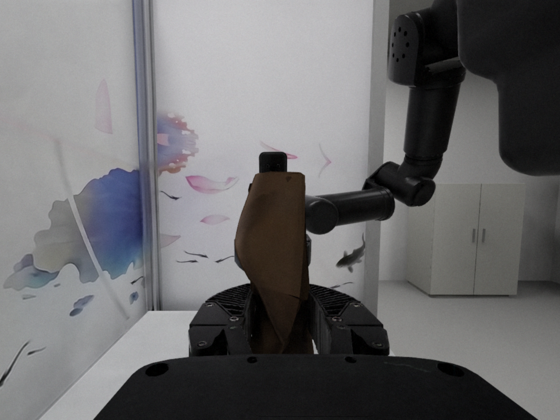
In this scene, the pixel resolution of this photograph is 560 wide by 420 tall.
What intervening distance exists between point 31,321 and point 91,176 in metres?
0.29

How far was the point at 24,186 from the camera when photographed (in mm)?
375

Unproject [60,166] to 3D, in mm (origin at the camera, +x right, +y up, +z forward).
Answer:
(-423, 83, 441)

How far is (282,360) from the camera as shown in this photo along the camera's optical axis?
0.199ft

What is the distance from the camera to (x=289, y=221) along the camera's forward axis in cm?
15.2

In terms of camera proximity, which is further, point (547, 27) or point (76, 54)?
point (76, 54)

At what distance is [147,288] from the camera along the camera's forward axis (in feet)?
2.45

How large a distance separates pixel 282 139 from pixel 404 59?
0.39 m

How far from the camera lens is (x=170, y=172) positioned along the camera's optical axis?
75.5 cm

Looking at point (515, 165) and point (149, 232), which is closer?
point (515, 165)

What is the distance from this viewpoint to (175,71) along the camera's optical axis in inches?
28.86

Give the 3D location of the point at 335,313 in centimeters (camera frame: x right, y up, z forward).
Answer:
(2.9, -5.4, 12.8)

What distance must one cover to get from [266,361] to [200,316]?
0.07 metres

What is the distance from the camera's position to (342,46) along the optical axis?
752mm

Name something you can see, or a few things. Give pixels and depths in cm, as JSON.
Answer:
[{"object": "brown cloth", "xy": [271, 193], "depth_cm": 16.4}]

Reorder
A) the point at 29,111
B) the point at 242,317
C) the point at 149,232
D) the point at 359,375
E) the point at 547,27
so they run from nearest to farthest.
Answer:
1. the point at 359,375
2. the point at 242,317
3. the point at 547,27
4. the point at 29,111
5. the point at 149,232

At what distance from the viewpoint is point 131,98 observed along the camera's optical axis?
678 millimetres

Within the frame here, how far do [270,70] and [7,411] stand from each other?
0.92 meters
